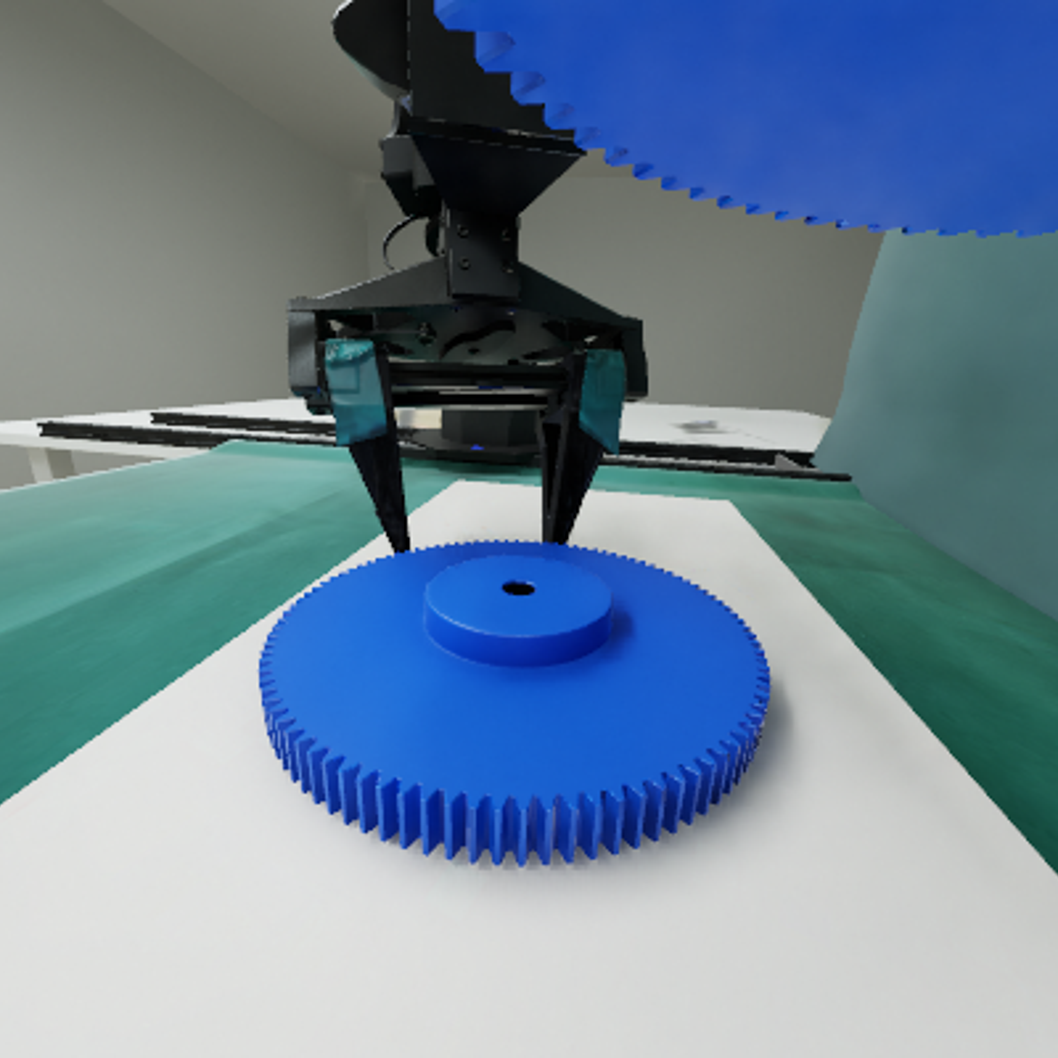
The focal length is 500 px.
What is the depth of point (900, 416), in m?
0.47
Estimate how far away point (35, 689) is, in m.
0.17
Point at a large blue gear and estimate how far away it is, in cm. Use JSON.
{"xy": [461, 728], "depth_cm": 11.1}
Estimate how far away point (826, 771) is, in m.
0.12
